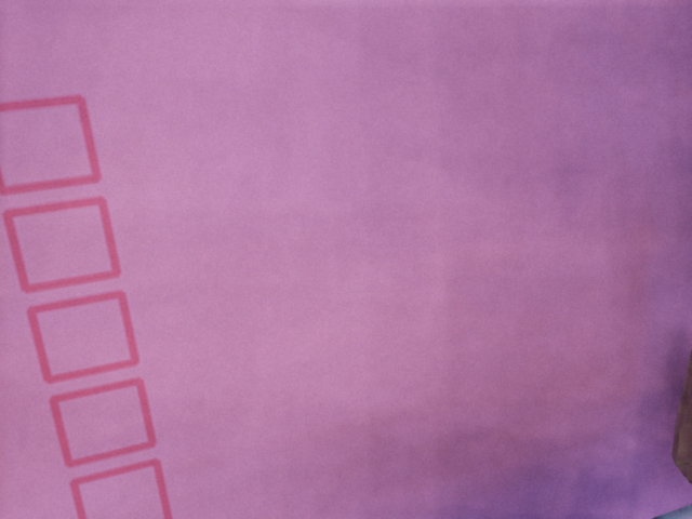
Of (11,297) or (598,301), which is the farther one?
(598,301)

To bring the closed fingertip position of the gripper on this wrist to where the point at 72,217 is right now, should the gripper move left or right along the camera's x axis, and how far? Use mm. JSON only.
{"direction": "left", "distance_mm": 23}

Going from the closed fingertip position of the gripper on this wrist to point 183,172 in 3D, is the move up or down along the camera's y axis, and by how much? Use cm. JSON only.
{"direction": "up", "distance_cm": 1.9}

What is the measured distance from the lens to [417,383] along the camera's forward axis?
73 mm

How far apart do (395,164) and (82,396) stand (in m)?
0.04

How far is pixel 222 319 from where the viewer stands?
64 millimetres

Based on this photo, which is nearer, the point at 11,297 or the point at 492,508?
the point at 11,297

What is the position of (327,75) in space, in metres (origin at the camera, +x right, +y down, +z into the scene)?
(-0.002, -0.018, 0.062)

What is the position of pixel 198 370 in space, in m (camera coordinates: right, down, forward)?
(-0.015, 0.011, 0.065)

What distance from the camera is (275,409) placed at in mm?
68

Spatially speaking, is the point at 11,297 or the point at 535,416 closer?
the point at 11,297

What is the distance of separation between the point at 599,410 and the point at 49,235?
67 millimetres

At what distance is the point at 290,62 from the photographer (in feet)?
0.20

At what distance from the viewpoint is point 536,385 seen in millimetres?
78

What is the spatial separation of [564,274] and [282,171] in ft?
0.12

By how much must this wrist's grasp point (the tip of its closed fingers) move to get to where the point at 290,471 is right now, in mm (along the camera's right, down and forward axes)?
(-5, 12, 0)

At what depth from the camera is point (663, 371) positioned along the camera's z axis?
85mm

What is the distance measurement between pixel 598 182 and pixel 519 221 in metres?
0.01

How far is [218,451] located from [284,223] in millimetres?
25

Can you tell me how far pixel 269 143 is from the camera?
0.204 ft

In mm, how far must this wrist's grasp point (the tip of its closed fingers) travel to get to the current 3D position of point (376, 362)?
4

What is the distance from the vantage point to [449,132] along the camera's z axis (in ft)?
0.22

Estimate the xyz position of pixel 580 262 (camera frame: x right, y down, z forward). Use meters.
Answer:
(0.027, 0.000, 0.076)

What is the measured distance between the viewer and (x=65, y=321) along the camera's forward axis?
0.197ft
